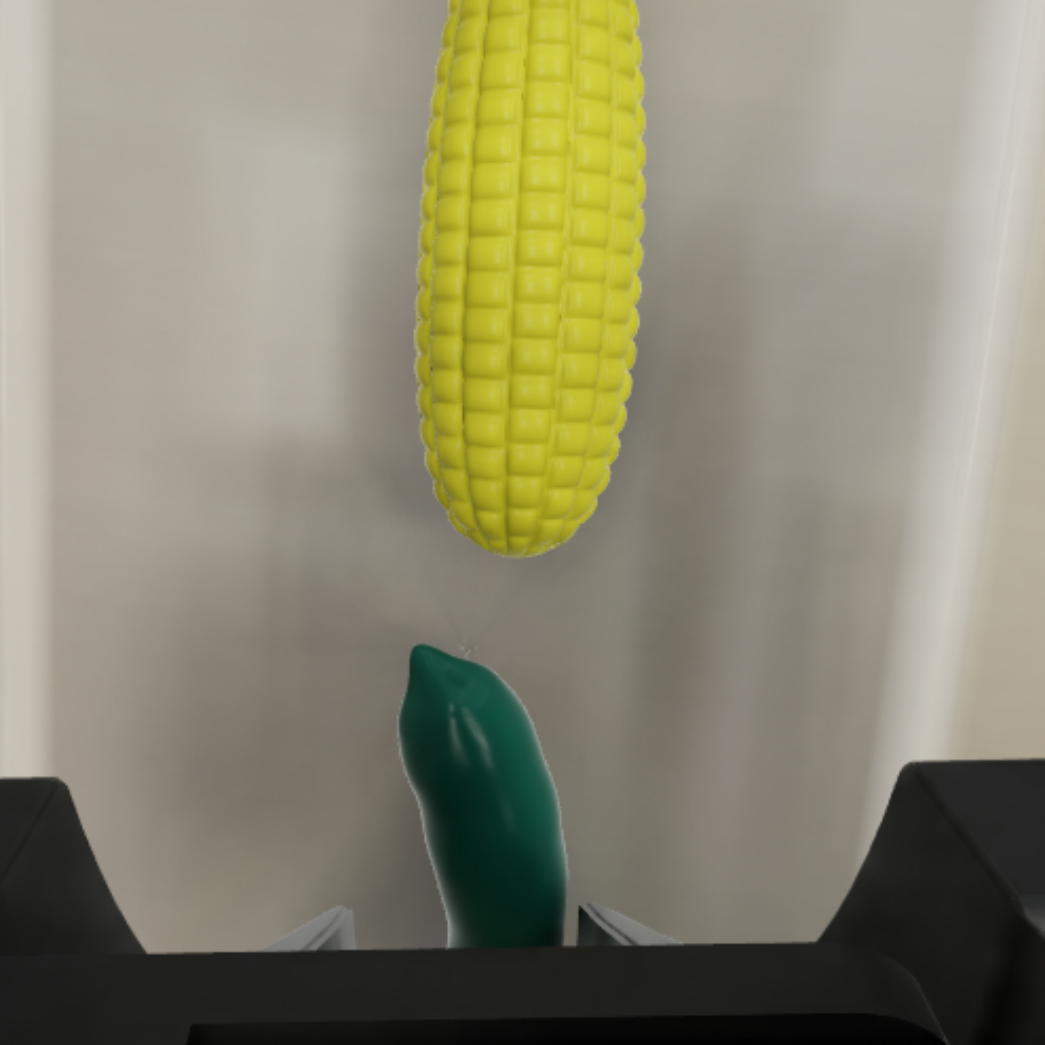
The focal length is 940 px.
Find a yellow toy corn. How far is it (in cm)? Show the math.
Location: (552, 378)
Opposite edges: (422, 196), (639, 208)
Size in the image = √((639 - 422)² + (208 - 196)²) = 217 px
Actual size ≈ 2.8 cm
Distance from the camera = focal length · actual size / size in the image = 940 · 2.8 / 217 = 12.1 cm
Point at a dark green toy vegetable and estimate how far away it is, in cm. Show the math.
Location: (520, 864)
Opposite edges: (420, 812), (553, 779)
Size in the image = √((553 - 420)² + (812 - 779)²) = 137 px
Actual size ≈ 2.1 cm
Distance from the camera = focal length · actual size / size in the image = 940 · 2.1 / 137 = 14.4 cm
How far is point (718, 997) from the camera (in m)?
0.036
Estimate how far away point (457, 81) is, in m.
0.118
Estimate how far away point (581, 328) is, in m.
0.117
